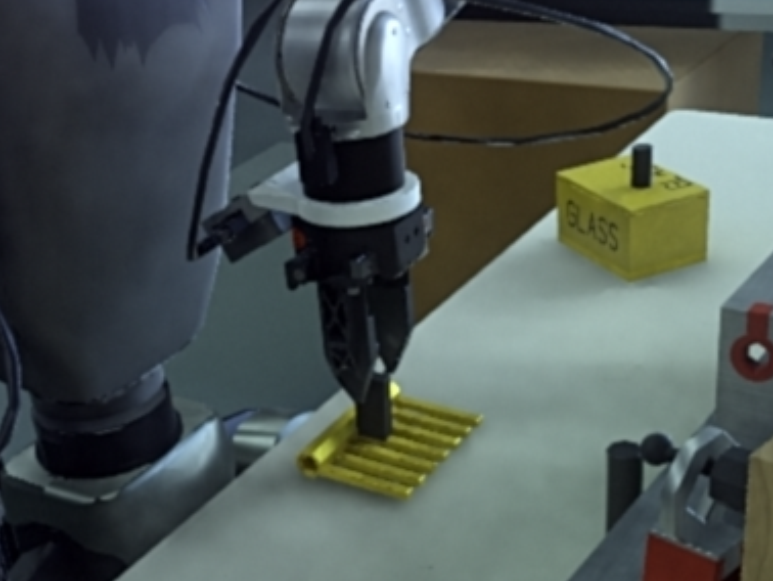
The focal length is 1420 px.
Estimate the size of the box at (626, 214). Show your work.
Real size ≈ 11.6 cm
Edges: (558, 234), (709, 191)
Size in the image = sqrt((709 - 558)^2 + (234 - 191)^2) = 157 px
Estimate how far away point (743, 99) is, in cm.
213.2
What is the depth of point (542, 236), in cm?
104.9
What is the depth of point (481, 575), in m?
0.690
